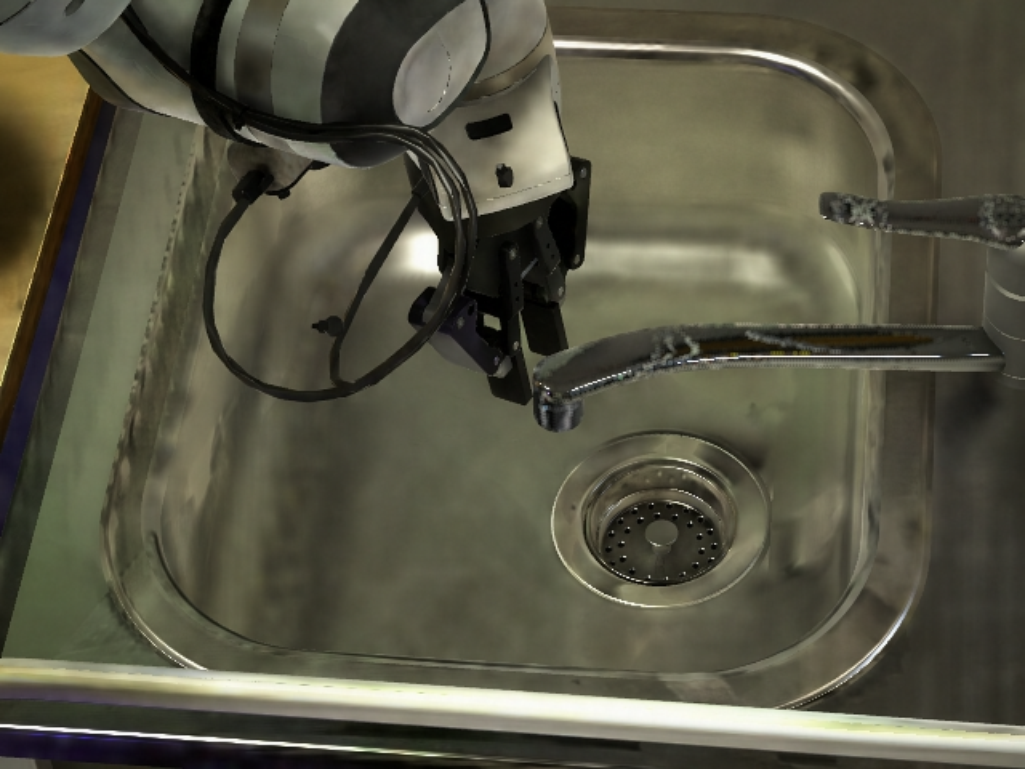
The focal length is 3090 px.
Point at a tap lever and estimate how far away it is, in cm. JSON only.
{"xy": [1000, 220], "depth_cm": 145.0}
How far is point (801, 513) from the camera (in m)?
1.66
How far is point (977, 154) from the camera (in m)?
1.62
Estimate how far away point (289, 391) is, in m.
1.41
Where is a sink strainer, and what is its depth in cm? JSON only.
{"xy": [630, 516], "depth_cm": 170.5}
